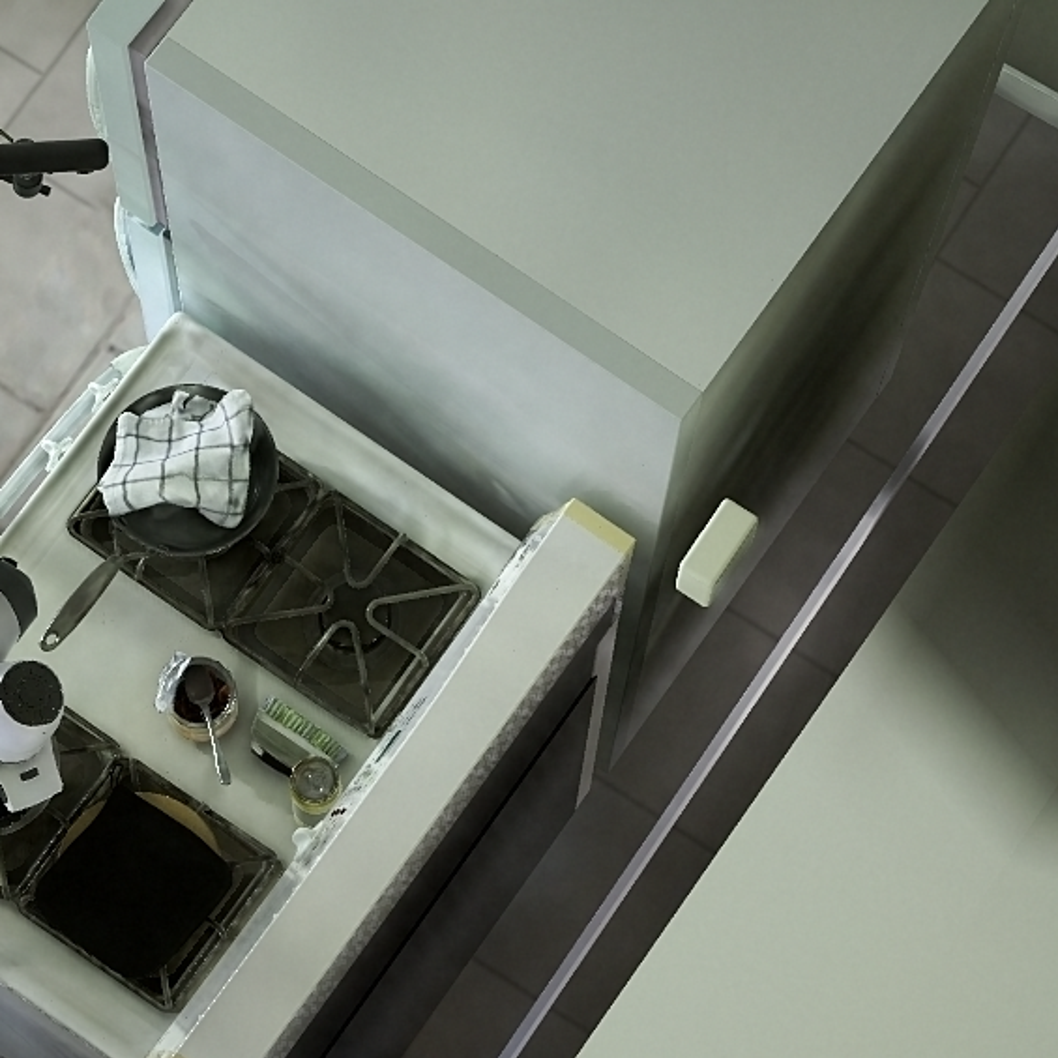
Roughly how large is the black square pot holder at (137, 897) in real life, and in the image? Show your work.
True size ≈ 17.7 cm
Opposite edges: (77, 945), (177, 820)
Size in the image = √((177 − 77)² + (945 − 820)²) = 160 px
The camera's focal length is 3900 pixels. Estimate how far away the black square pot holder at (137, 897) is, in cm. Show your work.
Distance = focal length × true size / size in the image = 3900 × 17.7 / 160 = 431.4 cm
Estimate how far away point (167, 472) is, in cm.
440.0
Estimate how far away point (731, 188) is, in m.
3.99
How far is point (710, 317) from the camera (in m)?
3.95
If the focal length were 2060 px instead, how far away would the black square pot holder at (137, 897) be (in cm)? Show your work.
Distance = focal length × true size / size in the image = 2060 × 17.7 / 160 = 227.9 cm
